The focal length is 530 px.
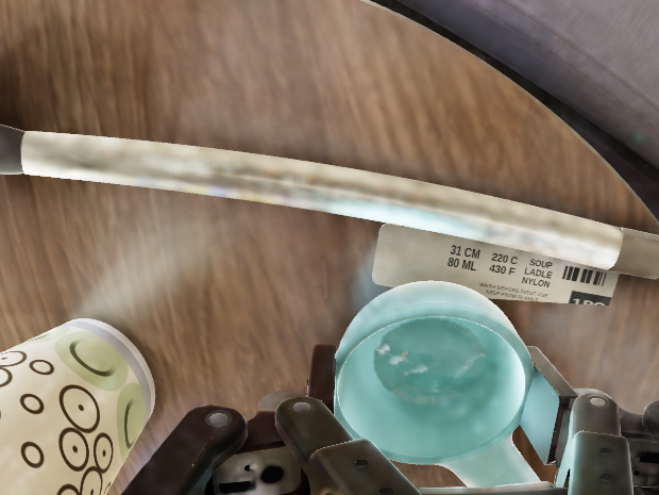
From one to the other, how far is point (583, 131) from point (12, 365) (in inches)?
46.65

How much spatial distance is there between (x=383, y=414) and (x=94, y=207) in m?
0.134

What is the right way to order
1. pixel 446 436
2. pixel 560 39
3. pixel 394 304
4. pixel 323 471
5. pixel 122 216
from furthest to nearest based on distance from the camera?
pixel 560 39 → pixel 122 216 → pixel 446 436 → pixel 394 304 → pixel 323 471

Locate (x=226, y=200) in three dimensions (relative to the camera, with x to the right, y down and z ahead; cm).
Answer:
(-3.6, -1.7, 18.4)

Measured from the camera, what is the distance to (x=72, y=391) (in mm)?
159

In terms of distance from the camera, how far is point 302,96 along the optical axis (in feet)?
0.560

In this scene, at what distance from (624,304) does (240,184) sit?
0.451 feet

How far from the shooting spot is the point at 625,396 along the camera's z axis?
17.8cm

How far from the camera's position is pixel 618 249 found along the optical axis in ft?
0.500

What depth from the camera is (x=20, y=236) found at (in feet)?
0.671

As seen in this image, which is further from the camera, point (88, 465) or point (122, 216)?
point (122, 216)

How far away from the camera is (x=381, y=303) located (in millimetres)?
150

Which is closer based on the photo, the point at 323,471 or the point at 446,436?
the point at 323,471

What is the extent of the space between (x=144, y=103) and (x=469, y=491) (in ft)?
0.534

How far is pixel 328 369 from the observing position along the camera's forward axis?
14.1 centimetres

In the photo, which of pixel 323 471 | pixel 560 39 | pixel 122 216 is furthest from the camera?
pixel 560 39

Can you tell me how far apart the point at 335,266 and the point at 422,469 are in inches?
3.62

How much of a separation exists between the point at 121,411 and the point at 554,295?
161 mm

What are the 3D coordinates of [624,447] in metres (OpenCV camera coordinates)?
(0.058, 0.039, 0.088)

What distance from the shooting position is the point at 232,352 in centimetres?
20.0

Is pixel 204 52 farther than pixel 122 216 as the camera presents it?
No

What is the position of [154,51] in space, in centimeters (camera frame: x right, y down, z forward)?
(-6.3, -7.0, 17.5)

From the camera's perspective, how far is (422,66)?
16.2cm
